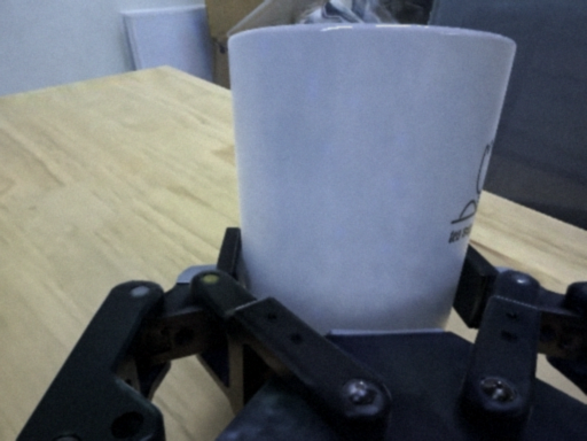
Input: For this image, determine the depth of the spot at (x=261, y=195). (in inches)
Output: 4.4 in.
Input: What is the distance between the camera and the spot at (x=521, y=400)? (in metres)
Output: 0.071 m.
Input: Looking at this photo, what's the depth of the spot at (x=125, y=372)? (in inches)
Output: 3.4 in.
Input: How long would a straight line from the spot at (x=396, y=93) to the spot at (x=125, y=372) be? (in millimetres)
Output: 85 mm.
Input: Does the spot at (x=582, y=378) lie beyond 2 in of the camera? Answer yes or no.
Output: Yes.
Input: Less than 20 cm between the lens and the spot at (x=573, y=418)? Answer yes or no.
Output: Yes.
